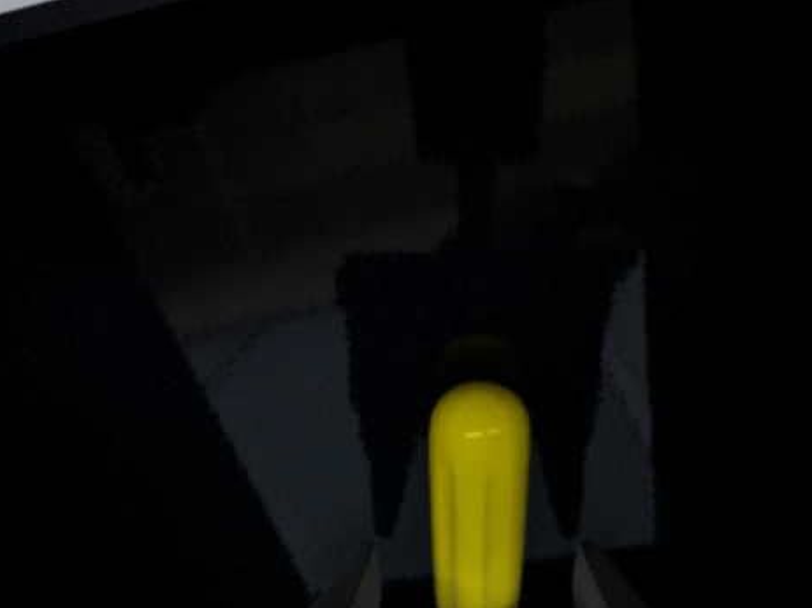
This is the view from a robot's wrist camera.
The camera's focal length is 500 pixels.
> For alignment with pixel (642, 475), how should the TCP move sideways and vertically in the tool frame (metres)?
For the TCP to aim directly at pixel (642, 475), the required in-plane correction is 0.033 metres right and 0.018 metres up.
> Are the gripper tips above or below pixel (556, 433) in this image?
In the image, the gripper tips are below pixel (556, 433).
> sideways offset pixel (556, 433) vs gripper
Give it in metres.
Lining my fingers up with pixel (556, 433) takes a sideways move of 0.015 metres right.
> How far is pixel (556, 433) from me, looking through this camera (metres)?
The camera sees pixel (556, 433) at a depth of 0.095 metres.
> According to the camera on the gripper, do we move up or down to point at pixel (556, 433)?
To aim directly at pixel (556, 433), the end effector must shift, in its own camera frame, up.
